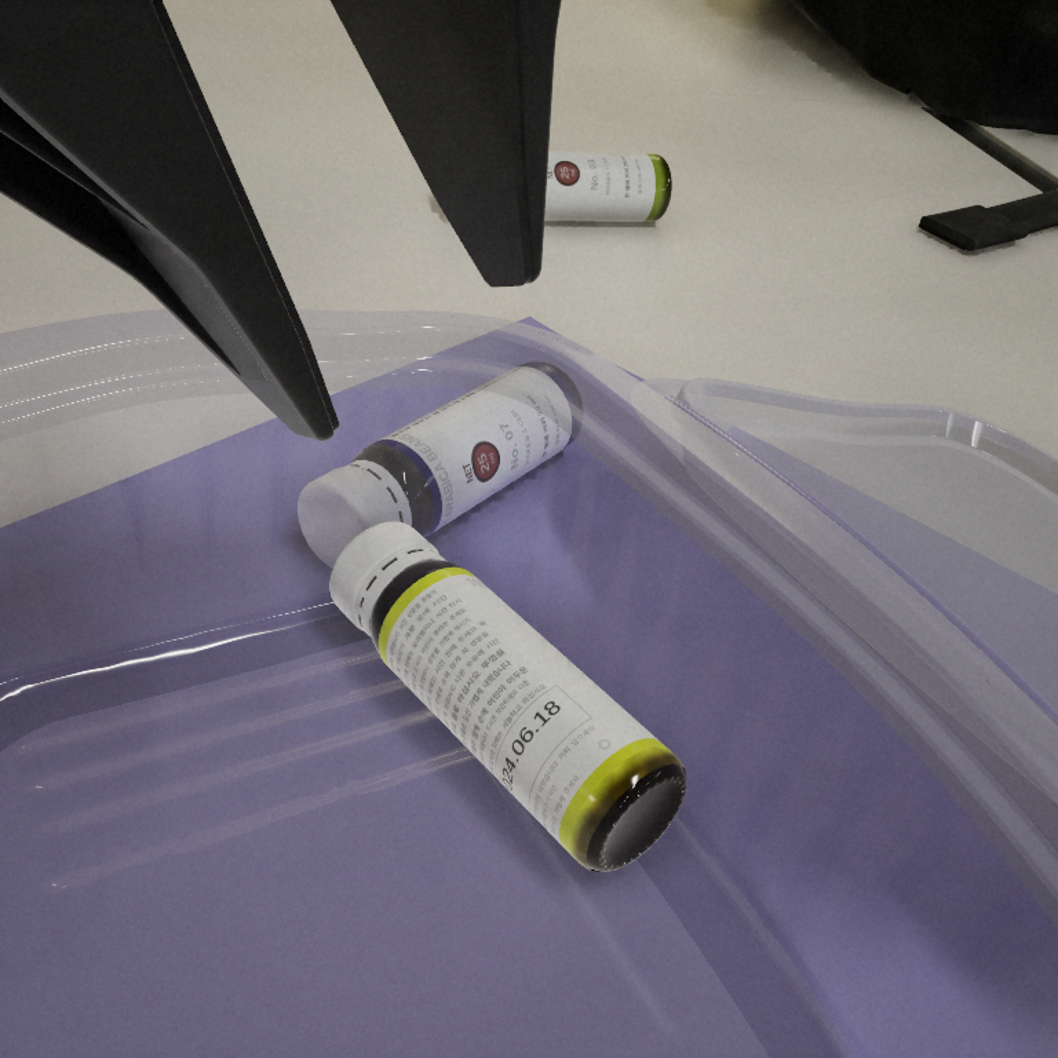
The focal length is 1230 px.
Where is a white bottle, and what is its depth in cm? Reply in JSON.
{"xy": [590, 784], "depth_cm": 19.6}
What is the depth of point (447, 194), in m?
0.163
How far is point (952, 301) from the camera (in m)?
0.433
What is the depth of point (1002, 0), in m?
0.586
